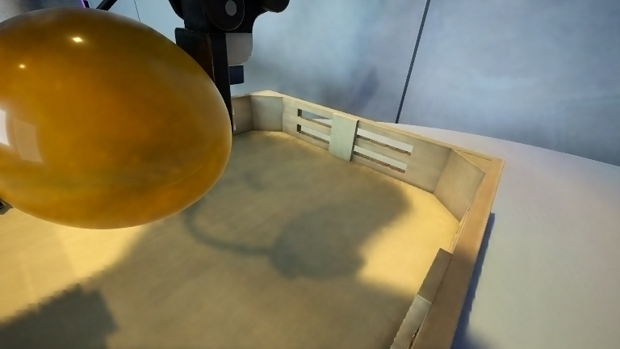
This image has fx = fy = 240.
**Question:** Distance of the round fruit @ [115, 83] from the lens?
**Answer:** about 50mm

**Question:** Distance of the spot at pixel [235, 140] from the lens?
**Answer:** about 305mm

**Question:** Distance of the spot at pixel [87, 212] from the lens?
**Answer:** about 54mm

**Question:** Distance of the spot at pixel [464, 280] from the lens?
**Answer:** about 95mm

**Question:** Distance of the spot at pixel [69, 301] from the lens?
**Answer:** about 125mm

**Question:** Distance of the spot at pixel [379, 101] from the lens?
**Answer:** about 1067mm

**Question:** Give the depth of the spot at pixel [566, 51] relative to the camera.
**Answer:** about 679mm

